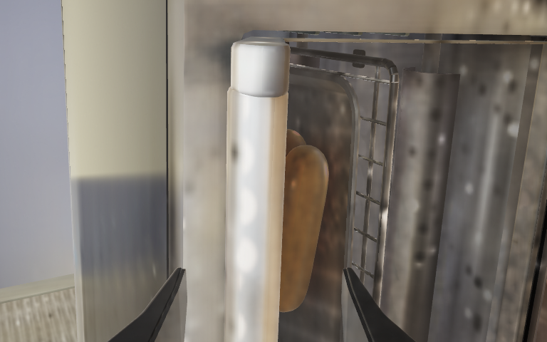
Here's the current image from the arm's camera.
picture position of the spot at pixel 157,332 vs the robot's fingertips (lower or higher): lower
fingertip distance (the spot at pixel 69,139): 0.313 m
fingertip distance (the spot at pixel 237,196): 0.031 m
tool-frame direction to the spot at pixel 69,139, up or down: down
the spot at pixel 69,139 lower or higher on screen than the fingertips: higher
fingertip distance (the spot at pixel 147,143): 0.106 m
